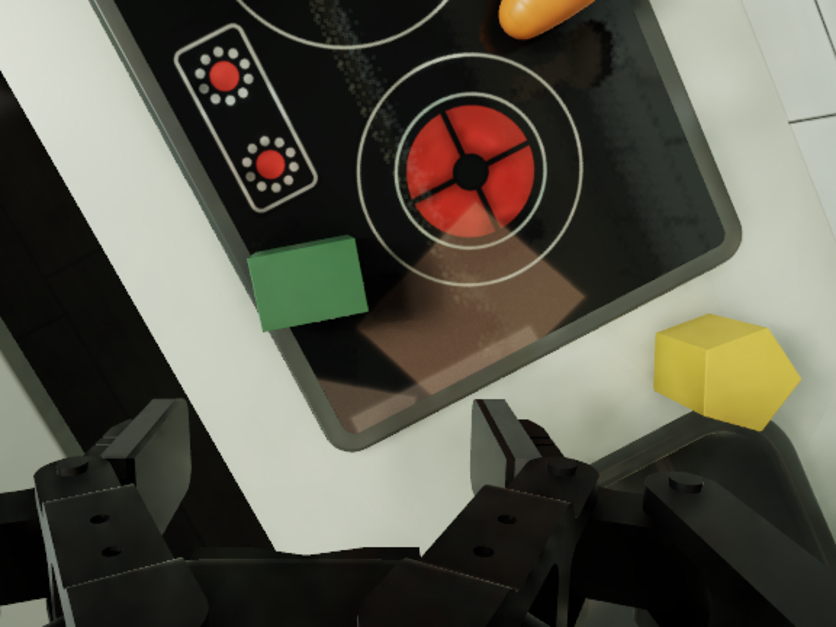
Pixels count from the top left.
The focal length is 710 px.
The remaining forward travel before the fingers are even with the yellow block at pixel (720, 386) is 9.8cm.
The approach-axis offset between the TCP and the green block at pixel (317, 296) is 8.5cm.
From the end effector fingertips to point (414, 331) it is 12.8cm.
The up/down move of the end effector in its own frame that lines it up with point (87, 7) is 12.0cm up.
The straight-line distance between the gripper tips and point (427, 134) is 15.3cm.
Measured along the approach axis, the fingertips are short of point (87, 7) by 12.7cm.
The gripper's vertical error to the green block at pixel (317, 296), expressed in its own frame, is 1.8cm up.
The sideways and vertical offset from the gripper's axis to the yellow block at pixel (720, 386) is 14.1cm right and 1.8cm down.
